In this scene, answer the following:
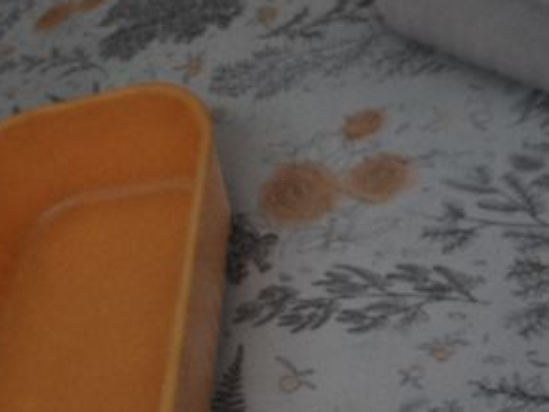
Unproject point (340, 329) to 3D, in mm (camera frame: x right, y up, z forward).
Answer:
(29, -56, 269)

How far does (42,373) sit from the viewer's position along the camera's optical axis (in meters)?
0.292

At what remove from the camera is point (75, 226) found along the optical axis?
0.350 m

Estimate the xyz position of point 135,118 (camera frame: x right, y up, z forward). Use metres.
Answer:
(-0.076, 0.047, 0.318)

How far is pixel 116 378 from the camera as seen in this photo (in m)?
0.279

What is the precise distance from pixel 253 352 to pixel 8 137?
7.35 inches

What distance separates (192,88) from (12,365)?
212mm

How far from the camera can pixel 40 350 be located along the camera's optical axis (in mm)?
301

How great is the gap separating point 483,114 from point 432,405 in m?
0.154

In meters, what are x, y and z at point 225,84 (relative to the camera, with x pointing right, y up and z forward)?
(-0.034, 0.079, 0.394)

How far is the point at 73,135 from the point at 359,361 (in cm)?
19.9

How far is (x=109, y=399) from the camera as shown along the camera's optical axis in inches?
10.75

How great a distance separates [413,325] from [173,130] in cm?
15.7

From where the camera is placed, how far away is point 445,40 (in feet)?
1.110

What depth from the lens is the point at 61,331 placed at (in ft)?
1.001

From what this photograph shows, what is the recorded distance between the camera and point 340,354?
0.262m

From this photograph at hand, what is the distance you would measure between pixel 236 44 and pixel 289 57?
0.152 ft

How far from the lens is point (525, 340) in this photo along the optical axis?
0.810 ft
